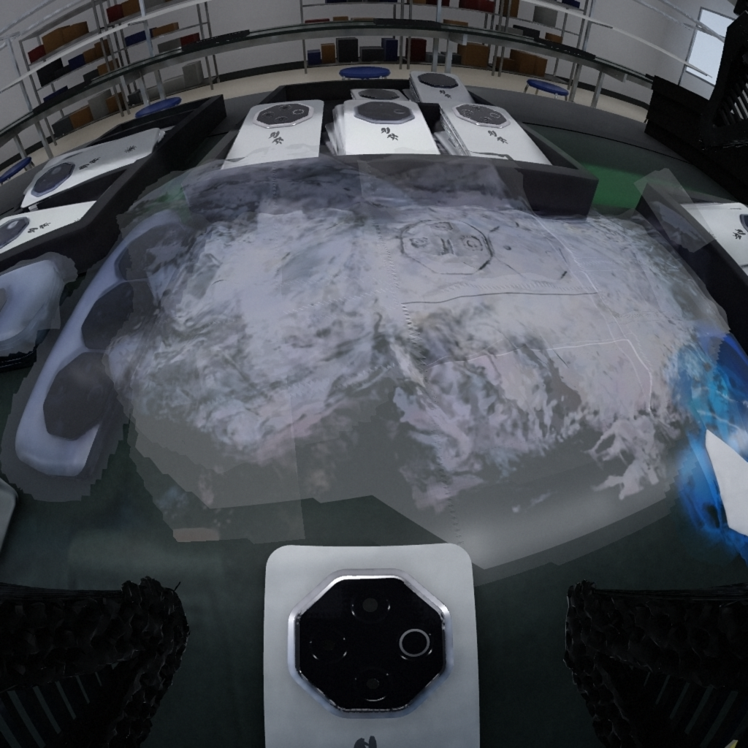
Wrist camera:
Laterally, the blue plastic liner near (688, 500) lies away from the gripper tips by 0.151 metres right.
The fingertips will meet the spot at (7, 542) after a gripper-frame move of 0.188 metres left, 0.028 metres down and 0.047 metres forward.
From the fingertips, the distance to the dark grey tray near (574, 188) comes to 0.281 metres.
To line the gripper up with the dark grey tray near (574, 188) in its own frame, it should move 0.144 metres right and 0.197 metres up.
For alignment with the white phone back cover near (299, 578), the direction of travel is left.
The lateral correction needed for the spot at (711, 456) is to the right.
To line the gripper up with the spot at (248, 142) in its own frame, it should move 0.106 metres left and 0.263 metres up.
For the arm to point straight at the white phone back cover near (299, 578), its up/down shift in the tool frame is 0.015 metres down.
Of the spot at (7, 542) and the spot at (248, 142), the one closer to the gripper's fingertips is the spot at (7, 542).
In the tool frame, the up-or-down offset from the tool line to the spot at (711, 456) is 0.017 metres up.
